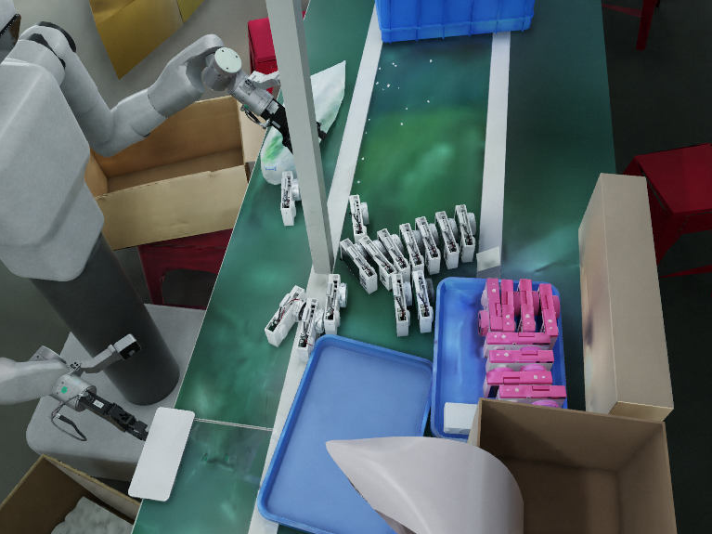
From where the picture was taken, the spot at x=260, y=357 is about 4.3 feet away.
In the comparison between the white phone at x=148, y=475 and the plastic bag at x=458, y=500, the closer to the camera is the plastic bag.
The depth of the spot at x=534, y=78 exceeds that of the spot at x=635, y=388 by 2.3 feet.
